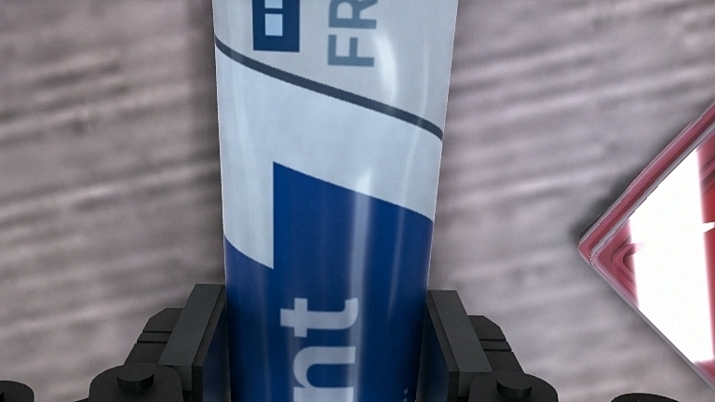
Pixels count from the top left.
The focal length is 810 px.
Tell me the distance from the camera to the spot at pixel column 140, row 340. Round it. 14 cm
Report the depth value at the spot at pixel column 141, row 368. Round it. 11 cm
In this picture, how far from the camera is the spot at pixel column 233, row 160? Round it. 14 cm
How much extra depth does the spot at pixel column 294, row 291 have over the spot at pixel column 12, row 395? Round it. 3 cm
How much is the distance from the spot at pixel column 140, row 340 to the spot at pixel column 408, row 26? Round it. 7 cm
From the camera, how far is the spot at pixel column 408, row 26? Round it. 13 cm
